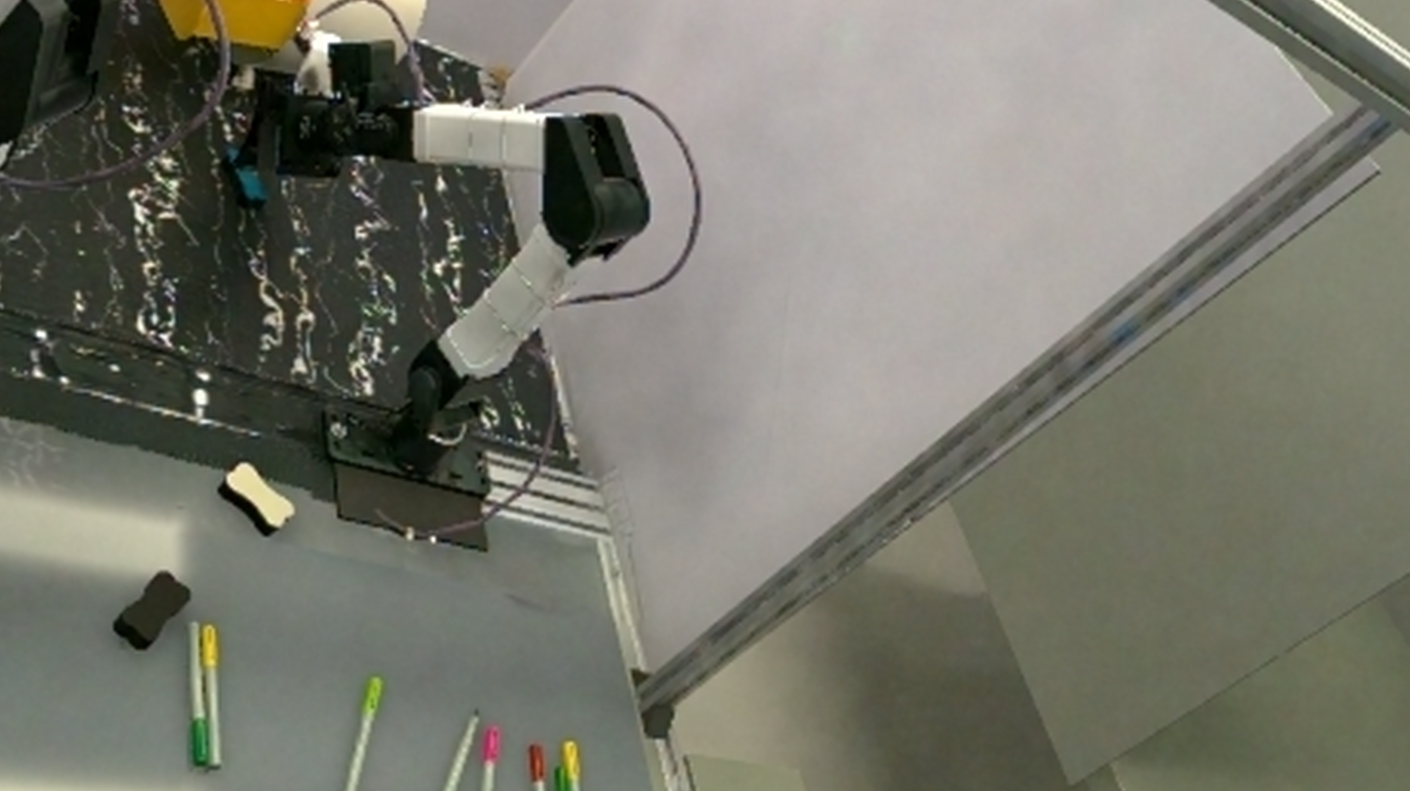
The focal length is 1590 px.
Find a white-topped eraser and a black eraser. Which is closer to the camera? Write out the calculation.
White-topped eraser: at (243, 476), depth ≈ 152.2 cm
Black eraser: at (142, 630), depth ≈ 134.2 cm
Comparison: 134.2 < 152.2
Closer to the camera: black eraser
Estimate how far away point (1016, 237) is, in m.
1.475
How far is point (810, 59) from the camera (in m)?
1.732
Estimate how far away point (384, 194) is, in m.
1.994
